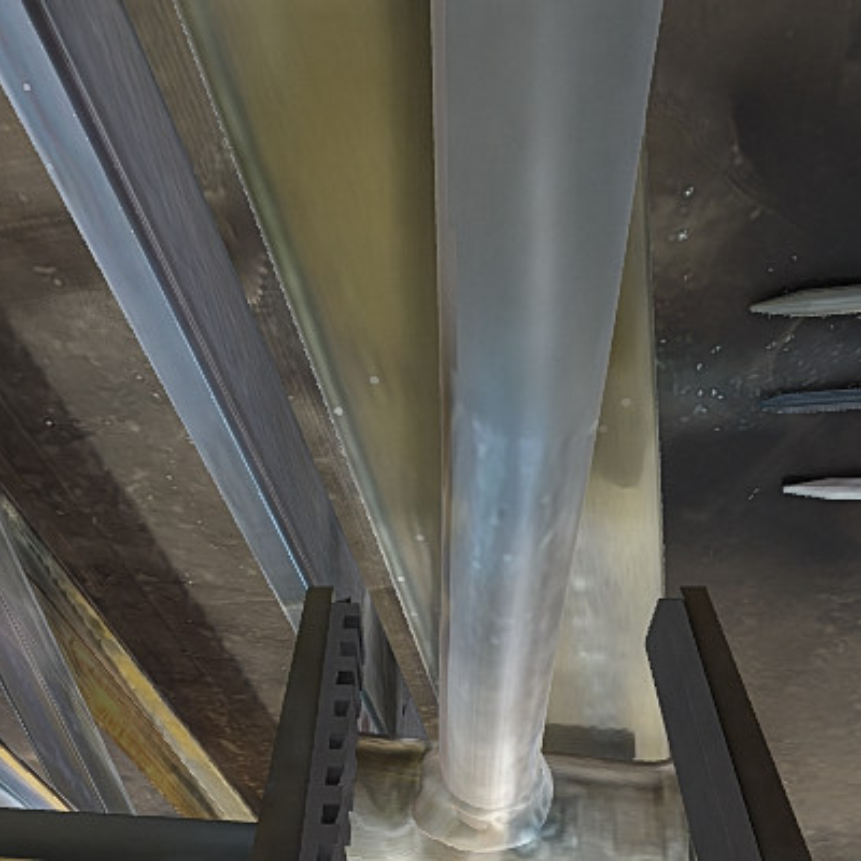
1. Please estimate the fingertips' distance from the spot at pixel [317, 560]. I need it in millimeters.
175
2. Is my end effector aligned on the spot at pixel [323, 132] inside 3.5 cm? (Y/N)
N
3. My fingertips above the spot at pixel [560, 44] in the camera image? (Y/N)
N
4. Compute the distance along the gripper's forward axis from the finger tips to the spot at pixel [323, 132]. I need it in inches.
1.3
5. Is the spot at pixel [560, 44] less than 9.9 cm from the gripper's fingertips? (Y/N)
Y
